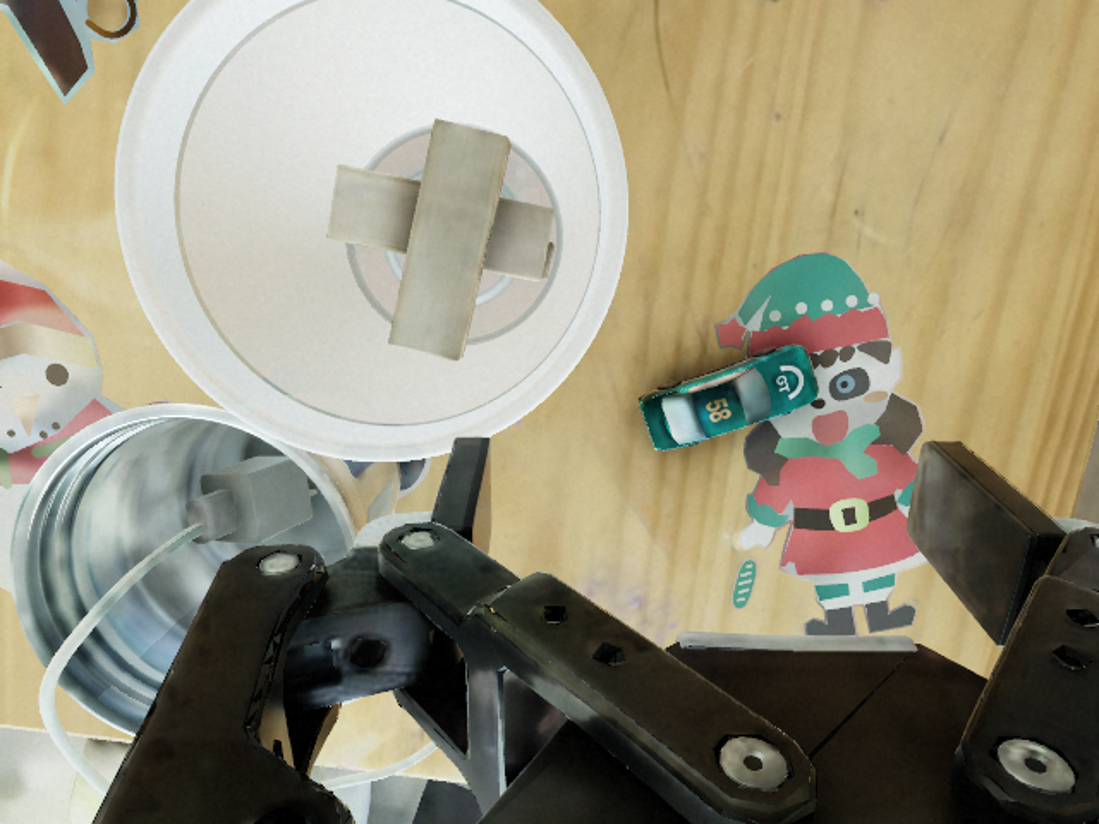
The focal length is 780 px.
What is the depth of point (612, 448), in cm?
32.6
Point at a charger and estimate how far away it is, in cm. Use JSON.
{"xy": [248, 493], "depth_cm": 28.1}
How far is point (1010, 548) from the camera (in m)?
0.125
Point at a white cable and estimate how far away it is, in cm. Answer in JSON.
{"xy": [48, 702], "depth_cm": 21.4}
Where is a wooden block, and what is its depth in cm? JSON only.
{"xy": [428, 278], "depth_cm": 26.0}
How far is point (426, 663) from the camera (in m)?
0.114
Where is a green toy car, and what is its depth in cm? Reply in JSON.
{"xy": [790, 378], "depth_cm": 30.5}
